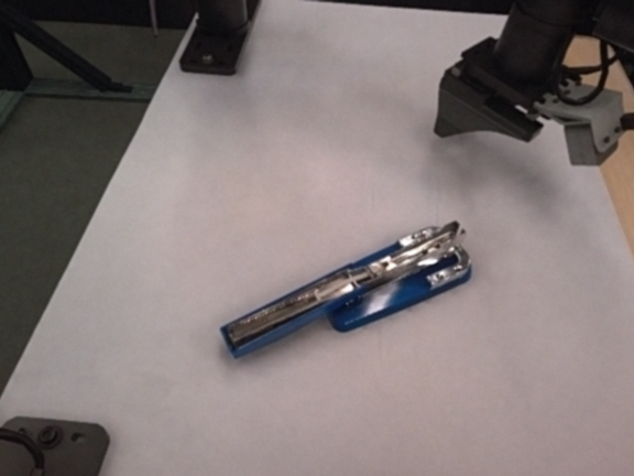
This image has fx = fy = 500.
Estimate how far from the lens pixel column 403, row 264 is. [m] approximately 0.409 m
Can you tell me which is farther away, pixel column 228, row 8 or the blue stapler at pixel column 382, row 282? pixel column 228, row 8
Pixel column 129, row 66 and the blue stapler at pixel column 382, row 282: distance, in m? approximately 1.648 m
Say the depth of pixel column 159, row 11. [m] approximately 1.827 m
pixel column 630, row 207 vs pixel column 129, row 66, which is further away pixel column 129, row 66
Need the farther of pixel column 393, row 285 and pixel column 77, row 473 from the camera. pixel column 393, row 285
